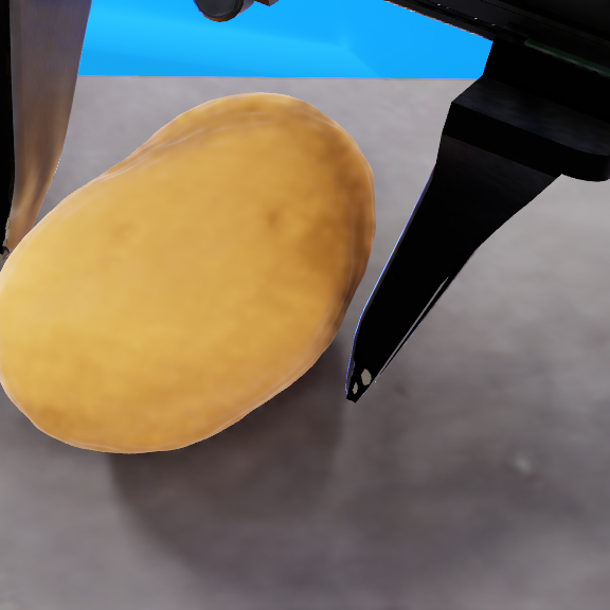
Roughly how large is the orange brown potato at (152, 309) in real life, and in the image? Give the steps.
Actual size: about 8.5 cm
Edge pixels: (18, 407), (364, 155)
Apparent size = sqrt((364 - 18)^2 + (407 - 155)^2) = 428 px
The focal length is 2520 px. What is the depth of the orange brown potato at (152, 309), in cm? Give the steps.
Distance from the camera = focal length * actual size / apparent size = 2520 * 8.5 / 428 = 50.0 cm
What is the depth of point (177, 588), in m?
0.490
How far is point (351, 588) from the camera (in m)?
0.489
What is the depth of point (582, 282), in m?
0.530
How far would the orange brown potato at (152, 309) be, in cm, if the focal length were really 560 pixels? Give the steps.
Distance from the camera = focal length * actual size / apparent size = 560 * 8.5 / 428 = 11.1 cm
